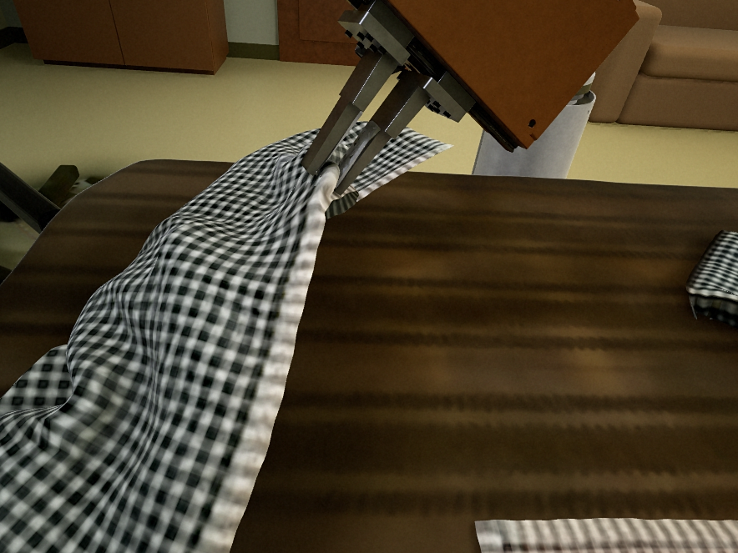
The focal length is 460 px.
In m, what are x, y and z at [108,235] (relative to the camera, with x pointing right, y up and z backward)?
(-0.241, 0.038, -0.423)

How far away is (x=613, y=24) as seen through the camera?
232 mm

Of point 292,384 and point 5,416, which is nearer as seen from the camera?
point 5,416

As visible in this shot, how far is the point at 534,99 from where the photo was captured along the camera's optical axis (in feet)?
0.78

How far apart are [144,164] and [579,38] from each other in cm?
47.2

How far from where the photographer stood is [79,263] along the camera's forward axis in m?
0.39

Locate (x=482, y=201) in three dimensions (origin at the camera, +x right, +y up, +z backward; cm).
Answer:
(12.8, 8.5, -52.5)

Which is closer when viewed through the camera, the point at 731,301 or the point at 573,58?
the point at 573,58

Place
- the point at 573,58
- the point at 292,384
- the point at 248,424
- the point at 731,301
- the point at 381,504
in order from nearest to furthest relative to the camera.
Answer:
the point at 248,424 < the point at 573,58 < the point at 381,504 < the point at 292,384 < the point at 731,301

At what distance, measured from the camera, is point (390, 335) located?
13.97 inches

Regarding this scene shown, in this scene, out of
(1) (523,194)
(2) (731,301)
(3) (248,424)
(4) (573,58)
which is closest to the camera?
(3) (248,424)

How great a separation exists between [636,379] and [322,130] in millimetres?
286

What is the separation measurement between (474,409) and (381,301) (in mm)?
117

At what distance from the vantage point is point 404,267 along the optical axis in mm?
421

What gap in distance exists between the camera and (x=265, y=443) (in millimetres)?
181

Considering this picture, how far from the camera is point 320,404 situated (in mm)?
303

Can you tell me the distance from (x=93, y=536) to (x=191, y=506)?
4.7 centimetres

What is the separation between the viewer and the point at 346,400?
30.7 cm

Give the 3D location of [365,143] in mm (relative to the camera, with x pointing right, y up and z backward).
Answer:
(-2, 68, -237)

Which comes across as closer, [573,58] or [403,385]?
[573,58]

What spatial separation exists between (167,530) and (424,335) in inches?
8.93

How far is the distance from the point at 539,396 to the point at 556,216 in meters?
0.26

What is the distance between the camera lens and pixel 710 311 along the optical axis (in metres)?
0.40
